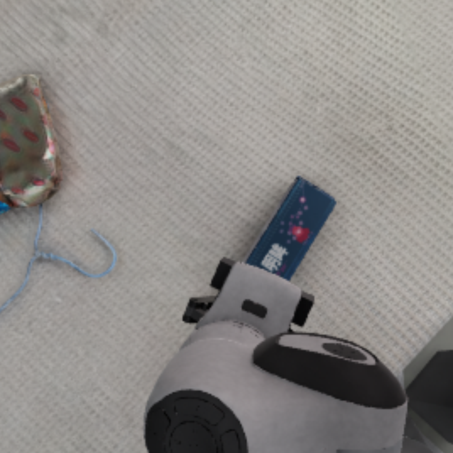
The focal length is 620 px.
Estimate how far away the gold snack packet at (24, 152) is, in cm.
80.0
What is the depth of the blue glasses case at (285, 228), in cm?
72.3
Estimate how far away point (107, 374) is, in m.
0.732
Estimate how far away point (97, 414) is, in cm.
72.1
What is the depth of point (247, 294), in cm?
52.3
